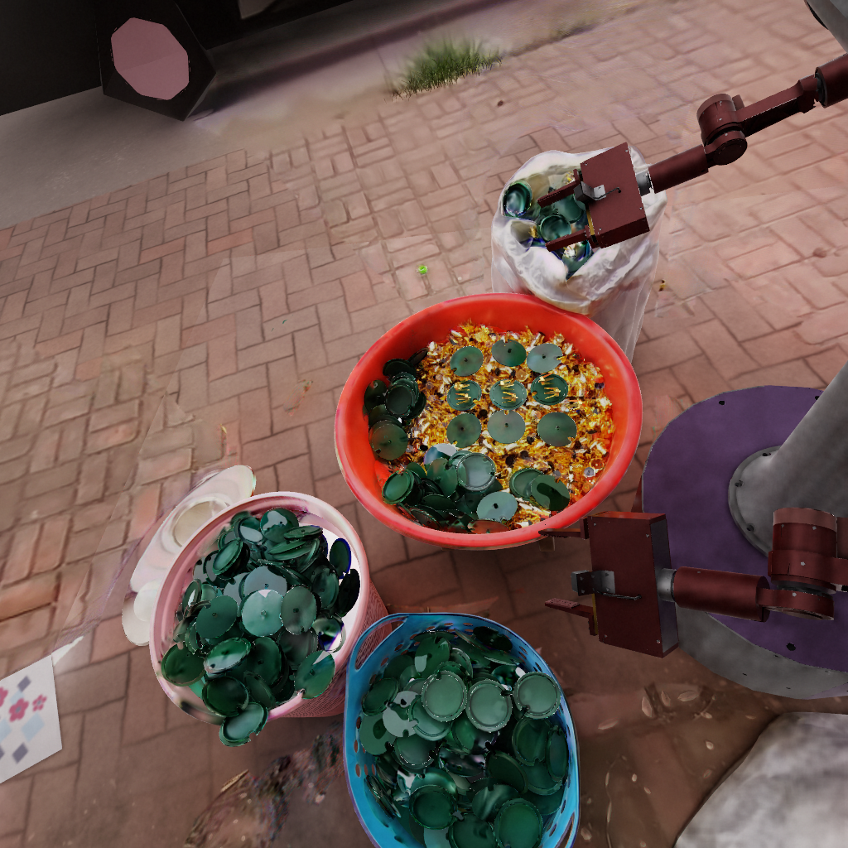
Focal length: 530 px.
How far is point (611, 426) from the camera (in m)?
1.054
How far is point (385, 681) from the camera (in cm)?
97.2
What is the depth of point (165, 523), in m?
1.479
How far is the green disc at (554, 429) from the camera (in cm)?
103.3
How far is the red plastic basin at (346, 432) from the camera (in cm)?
101.9
